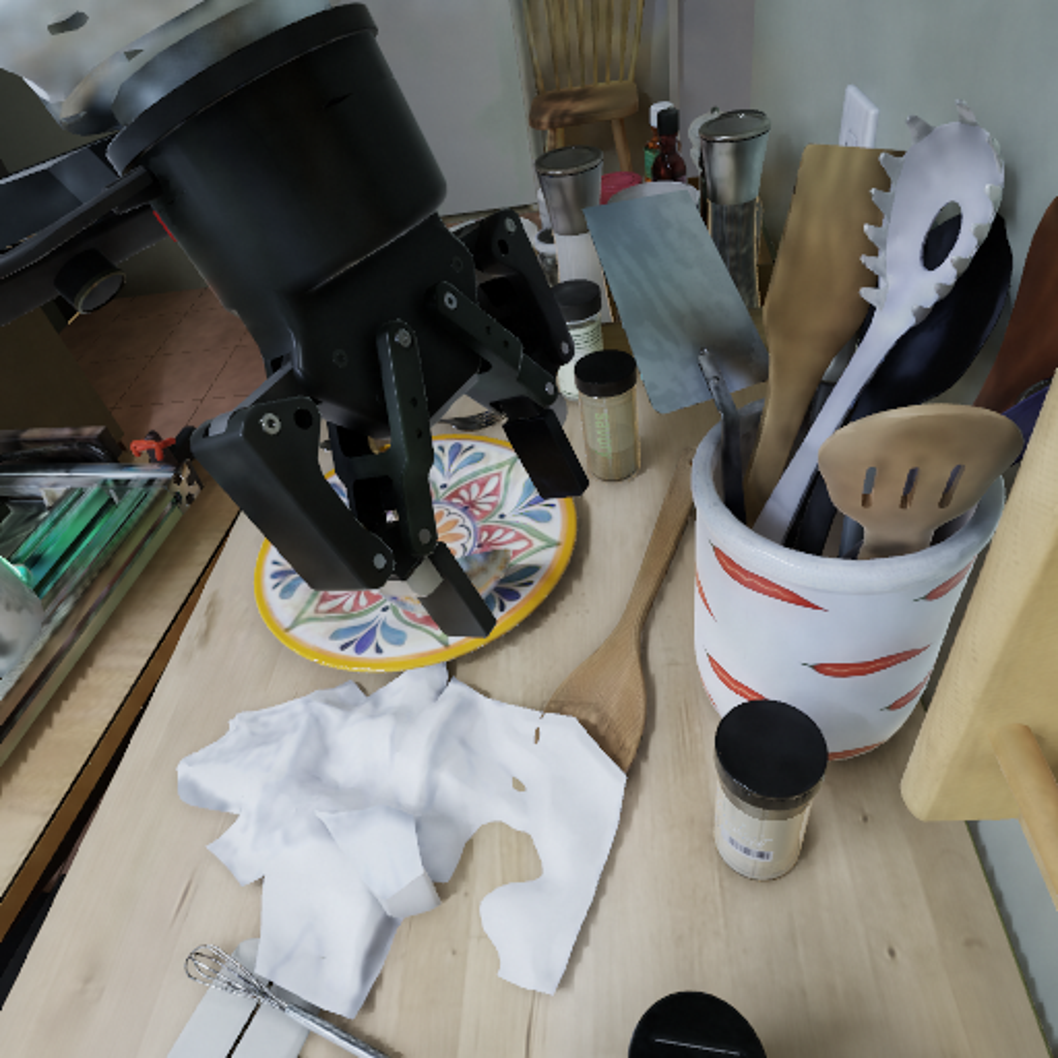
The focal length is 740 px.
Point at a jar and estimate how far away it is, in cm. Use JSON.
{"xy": [616, 457], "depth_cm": 62.2}
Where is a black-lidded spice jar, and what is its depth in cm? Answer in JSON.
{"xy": [769, 833], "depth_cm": 35.5}
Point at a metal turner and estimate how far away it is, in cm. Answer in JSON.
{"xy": [711, 321], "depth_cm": 39.4}
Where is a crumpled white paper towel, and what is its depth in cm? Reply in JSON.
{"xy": [366, 827], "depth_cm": 41.7}
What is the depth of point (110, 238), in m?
0.235
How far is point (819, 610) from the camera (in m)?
0.340
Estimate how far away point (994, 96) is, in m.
0.336
